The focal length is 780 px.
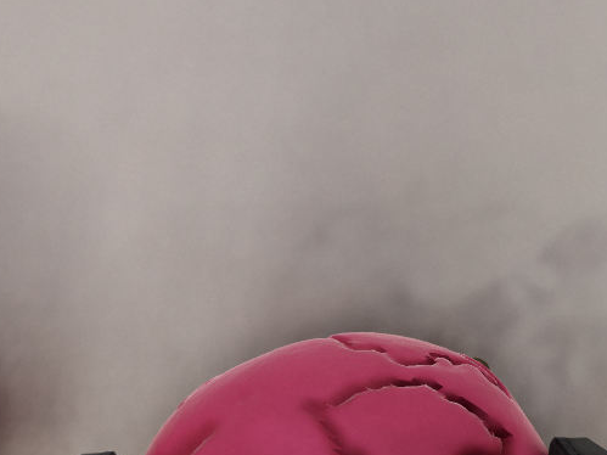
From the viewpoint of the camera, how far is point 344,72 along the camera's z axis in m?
0.148

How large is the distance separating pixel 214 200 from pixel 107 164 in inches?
0.90

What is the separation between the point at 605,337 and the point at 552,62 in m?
0.050

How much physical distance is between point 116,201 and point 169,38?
0.034 meters

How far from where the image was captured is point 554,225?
0.450ft

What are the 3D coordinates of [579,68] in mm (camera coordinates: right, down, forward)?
(50, -29, 141)

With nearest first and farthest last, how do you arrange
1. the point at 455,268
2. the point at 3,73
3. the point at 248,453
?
the point at 248,453 → the point at 455,268 → the point at 3,73

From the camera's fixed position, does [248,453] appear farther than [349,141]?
No

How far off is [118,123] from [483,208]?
7.2 centimetres

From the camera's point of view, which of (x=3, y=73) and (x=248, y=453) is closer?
(x=248, y=453)

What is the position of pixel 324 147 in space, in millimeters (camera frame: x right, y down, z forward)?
(4, -15, 146)

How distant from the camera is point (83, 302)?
0.487ft

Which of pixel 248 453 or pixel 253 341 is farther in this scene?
pixel 253 341

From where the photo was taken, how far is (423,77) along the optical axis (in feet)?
0.476

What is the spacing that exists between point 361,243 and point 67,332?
58mm

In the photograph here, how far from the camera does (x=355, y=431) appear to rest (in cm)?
8.2

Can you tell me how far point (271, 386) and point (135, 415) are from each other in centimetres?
6.2

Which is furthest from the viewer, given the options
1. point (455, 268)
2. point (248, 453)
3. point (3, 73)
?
point (3, 73)

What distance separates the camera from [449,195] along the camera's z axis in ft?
0.462

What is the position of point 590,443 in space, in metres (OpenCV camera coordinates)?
(0.033, 0.025, 0.090)

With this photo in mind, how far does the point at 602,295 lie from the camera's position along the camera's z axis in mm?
134

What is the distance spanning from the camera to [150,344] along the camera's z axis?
0.145m

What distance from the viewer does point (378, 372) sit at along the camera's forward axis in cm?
9.1
